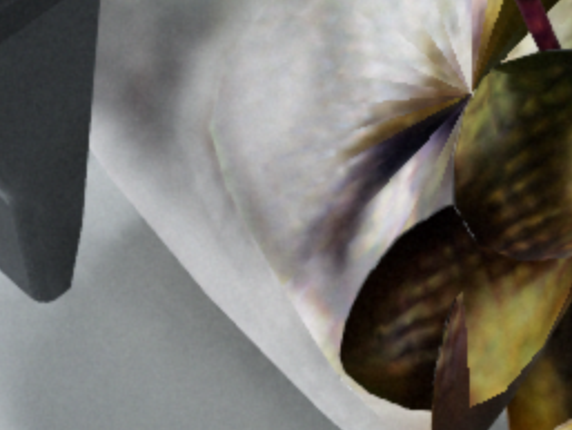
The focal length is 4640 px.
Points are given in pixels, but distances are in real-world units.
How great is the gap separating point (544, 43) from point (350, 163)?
28 mm

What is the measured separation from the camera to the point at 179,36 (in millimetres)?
432

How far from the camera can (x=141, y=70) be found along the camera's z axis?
0.437 meters

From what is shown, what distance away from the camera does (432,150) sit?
17.91 inches

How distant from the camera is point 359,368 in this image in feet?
1.380

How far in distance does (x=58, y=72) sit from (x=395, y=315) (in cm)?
4.5

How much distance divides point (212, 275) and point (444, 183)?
0.025m

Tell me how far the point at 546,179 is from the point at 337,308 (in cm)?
5.9

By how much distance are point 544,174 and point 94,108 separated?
68 mm

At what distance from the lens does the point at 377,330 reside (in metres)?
0.419

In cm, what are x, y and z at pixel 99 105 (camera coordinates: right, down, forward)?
(-1.8, -1.1, 45.2)

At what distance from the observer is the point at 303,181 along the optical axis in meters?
0.447

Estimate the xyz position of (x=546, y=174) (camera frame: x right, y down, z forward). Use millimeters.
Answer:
(22, -3, 401)

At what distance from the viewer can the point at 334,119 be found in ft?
1.463

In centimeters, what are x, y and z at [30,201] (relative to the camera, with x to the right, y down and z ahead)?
(-2.3, -0.1, 41.6)

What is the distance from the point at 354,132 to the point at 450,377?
1.42 inches

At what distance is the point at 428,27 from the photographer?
1.472 feet

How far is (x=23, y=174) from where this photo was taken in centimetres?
40.8
